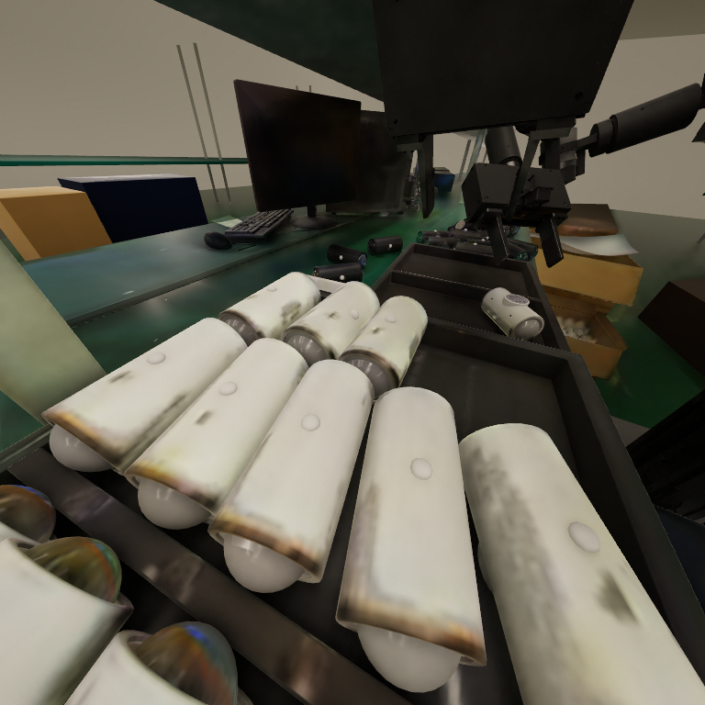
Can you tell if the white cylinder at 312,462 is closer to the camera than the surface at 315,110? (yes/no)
yes
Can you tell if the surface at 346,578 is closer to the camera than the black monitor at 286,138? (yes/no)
yes
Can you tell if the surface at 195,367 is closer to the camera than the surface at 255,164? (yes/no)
yes
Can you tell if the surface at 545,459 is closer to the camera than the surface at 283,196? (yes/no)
yes
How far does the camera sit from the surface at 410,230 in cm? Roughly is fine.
I'd say 104 centimeters.
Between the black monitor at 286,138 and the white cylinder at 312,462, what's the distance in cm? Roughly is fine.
104 centimeters or so.
